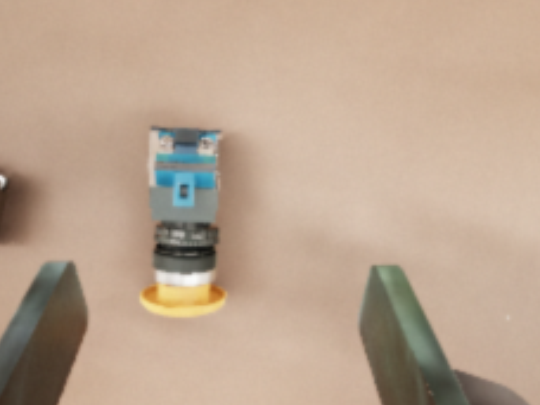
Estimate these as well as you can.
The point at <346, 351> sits 22.0 cm from the camera.
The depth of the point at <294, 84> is 20.0 cm.
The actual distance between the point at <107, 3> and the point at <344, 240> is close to 16.3 cm.
